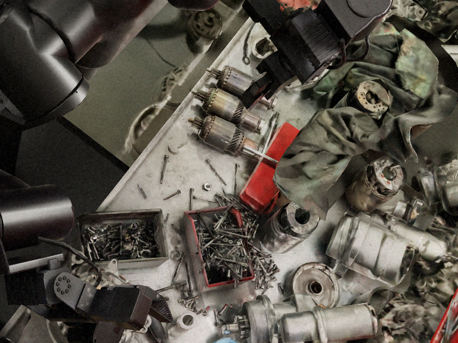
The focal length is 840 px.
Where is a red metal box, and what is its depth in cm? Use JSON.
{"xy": [263, 174], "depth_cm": 168.2}
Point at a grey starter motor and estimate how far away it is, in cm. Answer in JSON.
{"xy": [375, 242], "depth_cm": 163.6}
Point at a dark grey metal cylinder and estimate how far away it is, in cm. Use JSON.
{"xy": [277, 234], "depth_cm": 160.6}
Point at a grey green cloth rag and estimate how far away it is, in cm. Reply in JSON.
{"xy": [328, 154], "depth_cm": 161.6}
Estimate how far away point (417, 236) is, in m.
1.692
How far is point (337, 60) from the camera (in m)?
1.789
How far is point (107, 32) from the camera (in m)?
1.051
